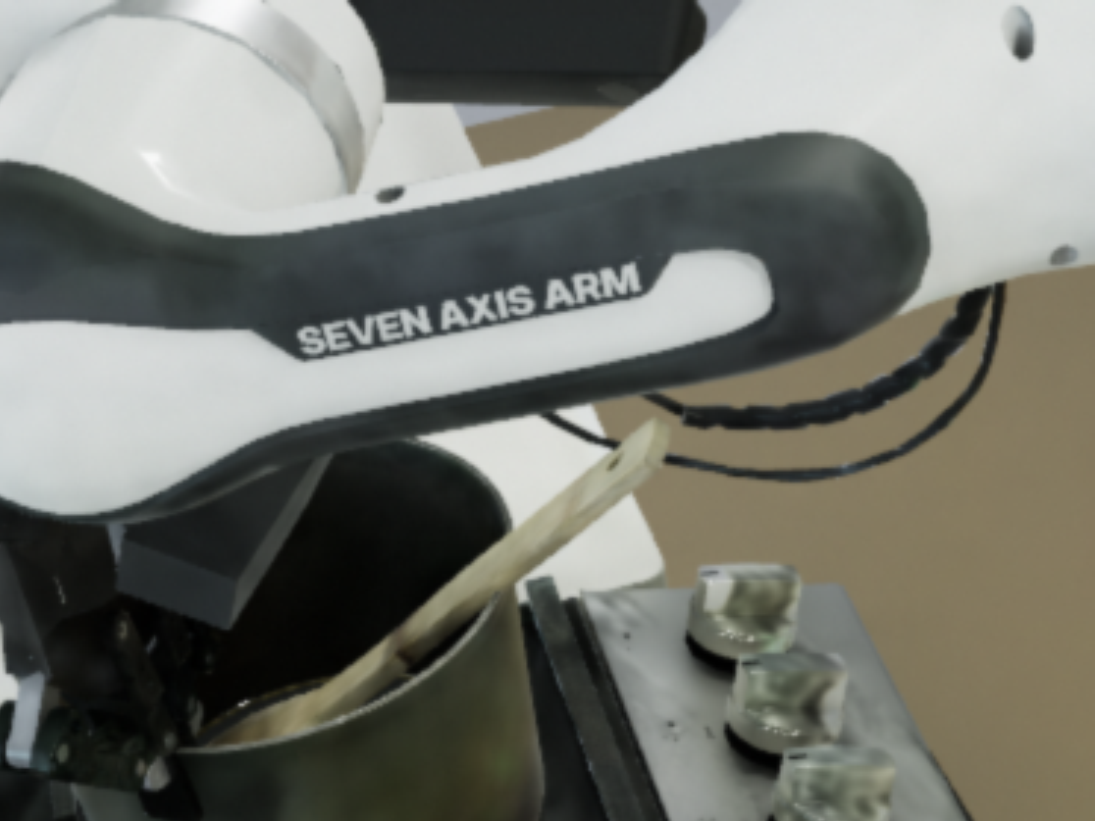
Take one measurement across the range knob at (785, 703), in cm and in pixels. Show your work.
Real size ≈ 5.2 cm
Endpoints: (727, 703), (841, 703)
Size in the image = 841 - 727 = 114 px
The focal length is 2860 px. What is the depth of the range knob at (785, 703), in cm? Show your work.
Depth = focal length · real size / size in the image = 2860 · 5.2 / 114 = 130.5 cm
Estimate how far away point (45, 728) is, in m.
0.898
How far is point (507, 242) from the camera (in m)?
0.660
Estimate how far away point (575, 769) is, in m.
1.298
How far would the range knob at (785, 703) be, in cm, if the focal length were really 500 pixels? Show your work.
Depth = focal length · real size / size in the image = 500 · 5.2 / 114 = 22.8 cm
